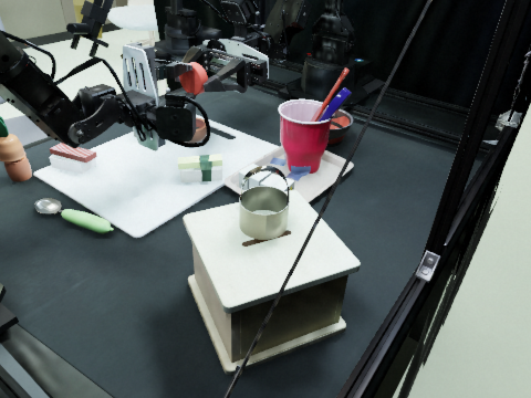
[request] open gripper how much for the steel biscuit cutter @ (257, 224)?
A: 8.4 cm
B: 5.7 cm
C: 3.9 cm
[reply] B: 5.7 cm
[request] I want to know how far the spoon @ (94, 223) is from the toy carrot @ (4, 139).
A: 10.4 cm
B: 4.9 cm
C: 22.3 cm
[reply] C: 22.3 cm
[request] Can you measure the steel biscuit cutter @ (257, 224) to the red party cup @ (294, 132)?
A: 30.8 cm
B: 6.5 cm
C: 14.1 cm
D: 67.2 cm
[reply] A: 30.8 cm
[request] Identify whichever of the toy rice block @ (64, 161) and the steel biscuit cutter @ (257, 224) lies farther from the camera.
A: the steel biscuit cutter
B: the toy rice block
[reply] B: the toy rice block
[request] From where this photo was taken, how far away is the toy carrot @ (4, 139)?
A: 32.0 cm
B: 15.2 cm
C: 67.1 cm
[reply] C: 67.1 cm
